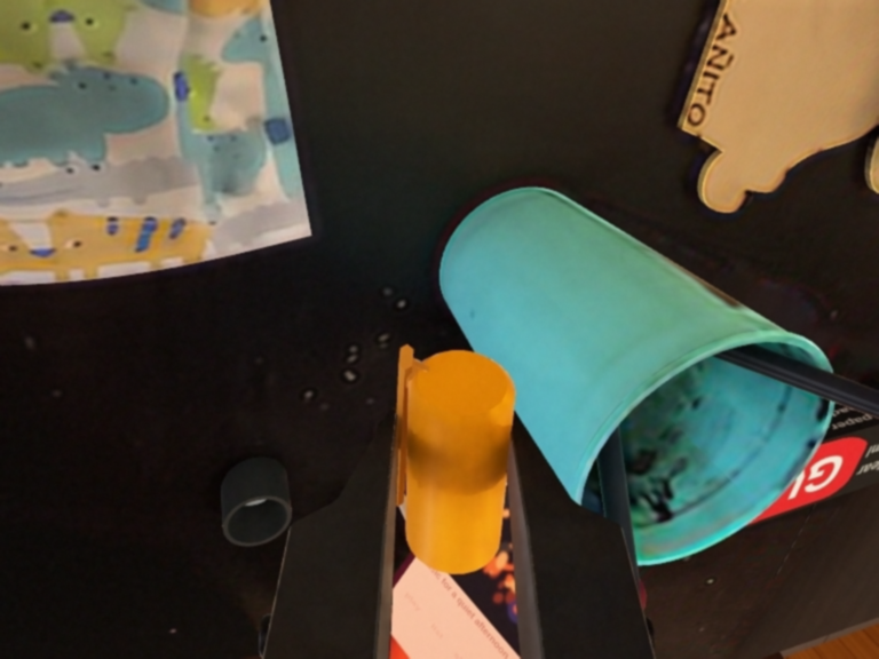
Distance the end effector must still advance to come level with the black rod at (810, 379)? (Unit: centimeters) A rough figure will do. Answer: 6 cm.
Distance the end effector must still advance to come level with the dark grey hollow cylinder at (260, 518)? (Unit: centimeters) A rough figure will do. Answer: 10 cm.
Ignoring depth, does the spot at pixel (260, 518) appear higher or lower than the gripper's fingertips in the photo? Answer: Lower.
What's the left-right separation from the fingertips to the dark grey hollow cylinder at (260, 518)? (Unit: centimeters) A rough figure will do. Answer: Left by 7 cm.
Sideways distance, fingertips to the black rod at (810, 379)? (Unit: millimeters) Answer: Right by 92 mm.
